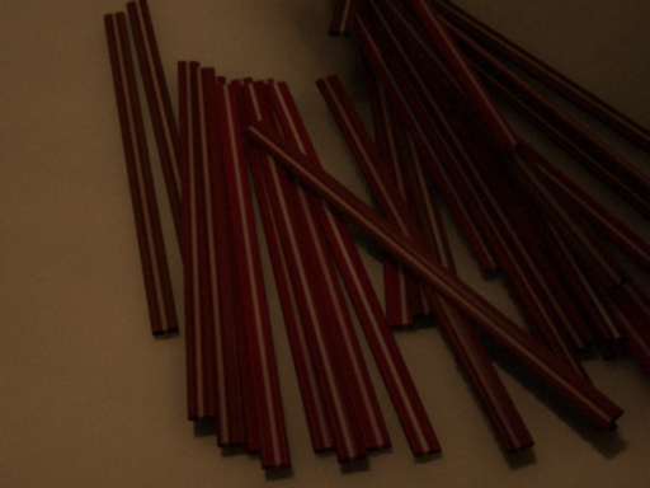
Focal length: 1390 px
### depth of the spot at pixel column 164, row 78 relative to the spot at pixel column 489, row 328, how much more
(A) 8 cm
(B) 12 cm
A

### Tell me the distance from the viewpoint to the spot at pixel column 629, row 346.
(A) 30 cm
(B) 18 cm
A

### The spot at pixel column 165, row 286 is how far from the camera?
(A) 19 cm
(B) 54 cm
(C) 32 cm
(D) 89 cm
C

